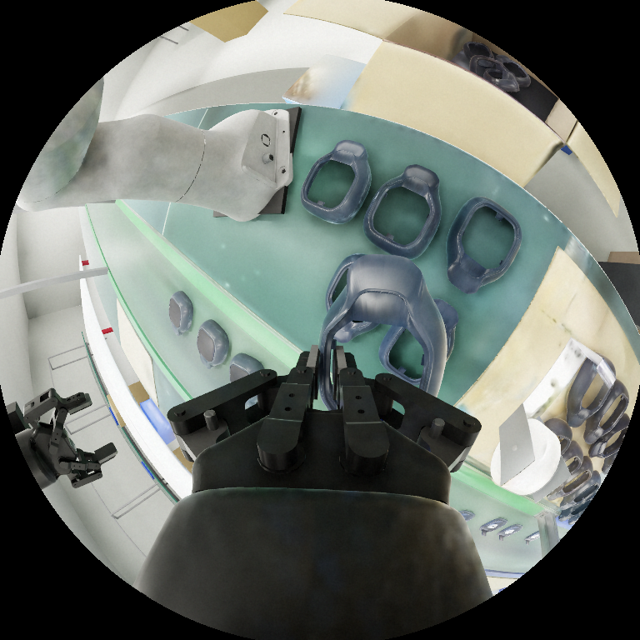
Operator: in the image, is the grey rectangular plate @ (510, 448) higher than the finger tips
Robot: no
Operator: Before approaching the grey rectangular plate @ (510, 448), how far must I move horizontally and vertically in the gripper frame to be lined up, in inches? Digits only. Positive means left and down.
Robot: [-10, 6]
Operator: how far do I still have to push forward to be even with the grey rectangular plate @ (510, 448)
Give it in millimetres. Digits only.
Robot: 6
